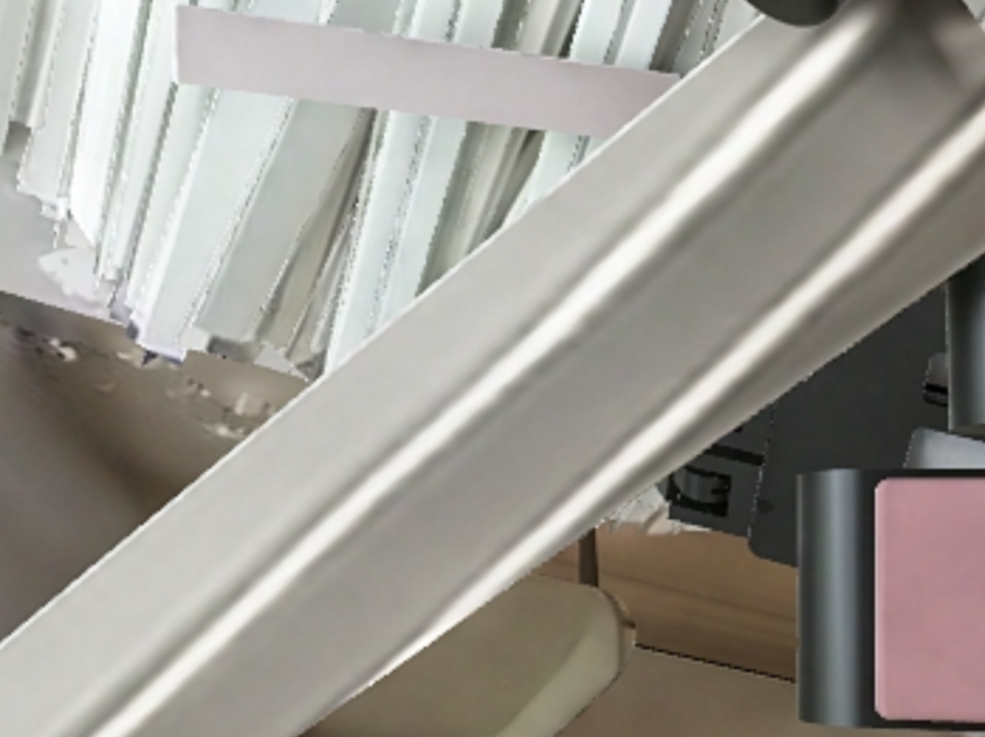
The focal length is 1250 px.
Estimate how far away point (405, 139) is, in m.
0.578
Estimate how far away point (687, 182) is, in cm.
13.0
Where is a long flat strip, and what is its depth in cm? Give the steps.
Location: (554, 105)
Endpoints: (417, 112), (427, 40)
Size in pixels = √((427 − 417)² + (112 − 40)²) = 73 px
Actual size ≈ 3.1 cm
Depth = focal length × actual size / size in pixels = 1250 × 3.1 / 73 = 53.1 cm
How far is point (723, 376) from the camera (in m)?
0.139
